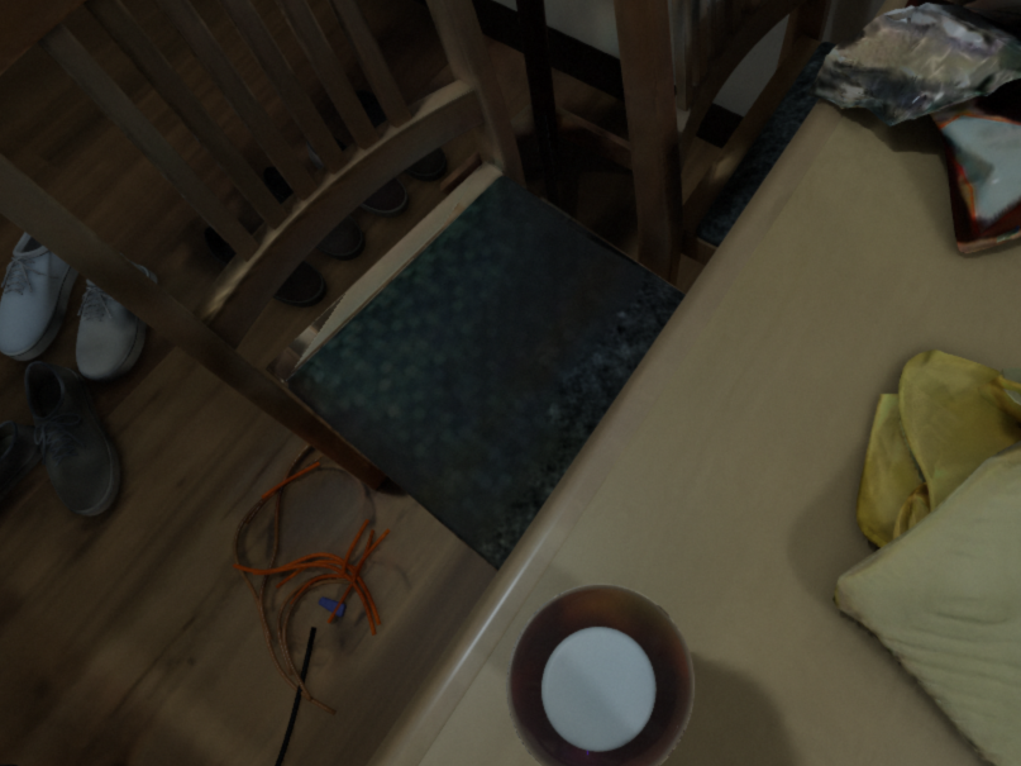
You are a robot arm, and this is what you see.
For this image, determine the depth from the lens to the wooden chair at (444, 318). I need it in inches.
I'd estimate 30.8 inches.
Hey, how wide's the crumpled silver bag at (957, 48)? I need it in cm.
About 7.0 centimetres.
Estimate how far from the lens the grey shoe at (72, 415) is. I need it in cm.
119.9 centimetres from the camera.
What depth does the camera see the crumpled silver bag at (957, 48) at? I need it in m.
About 0.442 metres.
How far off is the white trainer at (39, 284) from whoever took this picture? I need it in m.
Looks like 1.289 metres.
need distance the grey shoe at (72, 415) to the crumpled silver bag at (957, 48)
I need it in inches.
About 55.8 inches, straight-line.
